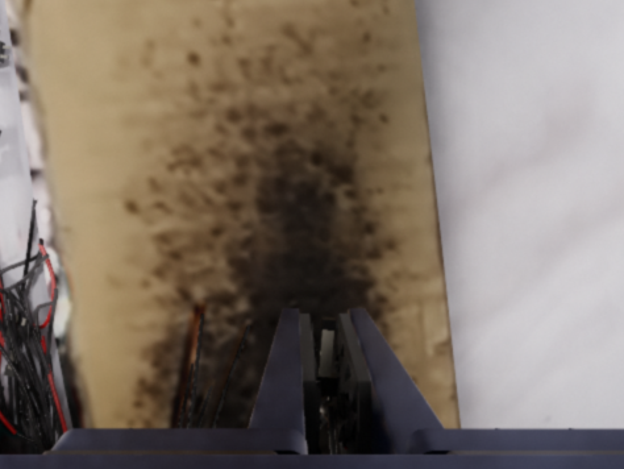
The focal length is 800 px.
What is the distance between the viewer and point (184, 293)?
0.230 m

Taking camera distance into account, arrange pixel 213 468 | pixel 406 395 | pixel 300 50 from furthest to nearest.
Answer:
pixel 300 50
pixel 406 395
pixel 213 468

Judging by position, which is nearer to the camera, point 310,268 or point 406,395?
point 406,395

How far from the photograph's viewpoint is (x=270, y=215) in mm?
227

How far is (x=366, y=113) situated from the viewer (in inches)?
8.79

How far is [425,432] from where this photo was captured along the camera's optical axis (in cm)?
8.4

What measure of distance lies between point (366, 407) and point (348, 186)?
11.2 centimetres

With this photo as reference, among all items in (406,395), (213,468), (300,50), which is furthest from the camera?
(300,50)

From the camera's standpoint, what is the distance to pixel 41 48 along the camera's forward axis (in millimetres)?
224

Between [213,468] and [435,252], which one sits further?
[435,252]

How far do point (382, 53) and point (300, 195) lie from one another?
4.6 cm

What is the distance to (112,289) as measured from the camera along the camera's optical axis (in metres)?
0.229

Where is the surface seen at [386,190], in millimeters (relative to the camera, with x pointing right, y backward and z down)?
(21, -226, -12)

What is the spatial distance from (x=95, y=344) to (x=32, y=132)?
0.064 meters

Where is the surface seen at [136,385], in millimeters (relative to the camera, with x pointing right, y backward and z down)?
(-51, -232, 44)

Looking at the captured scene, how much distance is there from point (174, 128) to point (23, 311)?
0.071 meters

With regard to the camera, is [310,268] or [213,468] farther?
[310,268]

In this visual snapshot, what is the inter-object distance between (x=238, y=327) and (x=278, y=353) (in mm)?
97

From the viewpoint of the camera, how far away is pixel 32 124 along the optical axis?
0.225 m

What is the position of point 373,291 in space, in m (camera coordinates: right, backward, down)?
(0.018, -0.230, 0.016)

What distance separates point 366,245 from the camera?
22.8 cm

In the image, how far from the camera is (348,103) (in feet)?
0.732

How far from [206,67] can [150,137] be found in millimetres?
25
